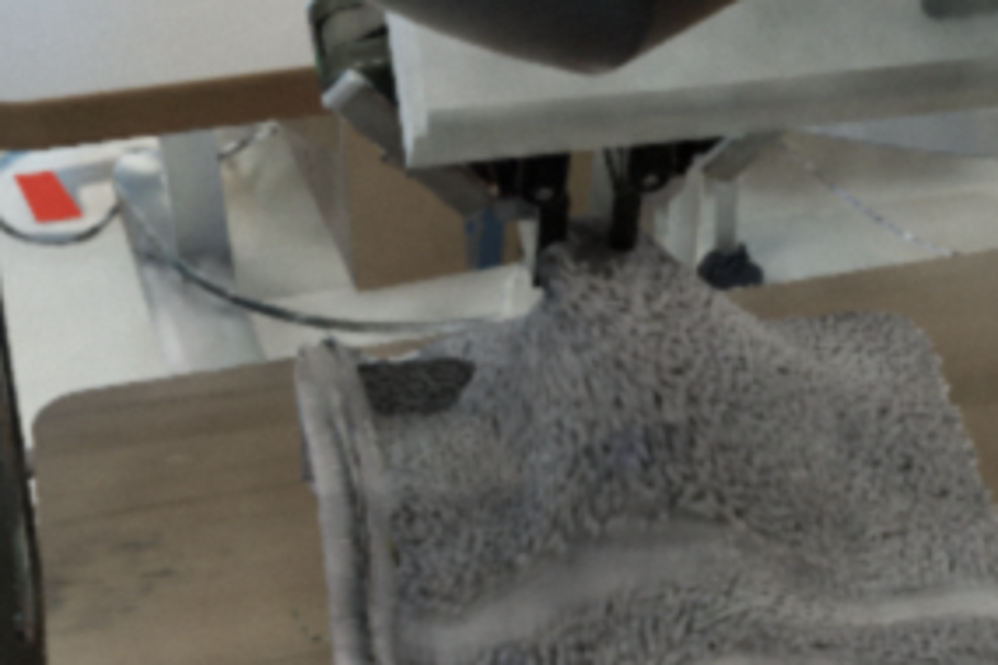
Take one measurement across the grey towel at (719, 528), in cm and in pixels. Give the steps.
Physical size ≈ 17.6 cm
Endpoints: (326, 563), (997, 505)
Size in the image = √((997 - 326)² + (563 - 505)²) = 674 px
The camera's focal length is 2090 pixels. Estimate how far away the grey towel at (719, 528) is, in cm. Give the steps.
Distance = focal length · physical size / size in the image = 2090 · 17.6 / 674 = 54.6 cm
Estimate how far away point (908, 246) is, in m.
2.112
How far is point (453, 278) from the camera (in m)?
2.062
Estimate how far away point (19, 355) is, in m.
1.948
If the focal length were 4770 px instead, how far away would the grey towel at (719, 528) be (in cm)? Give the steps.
Distance = focal length · physical size / size in the image = 4770 · 17.6 / 674 = 124.6 cm
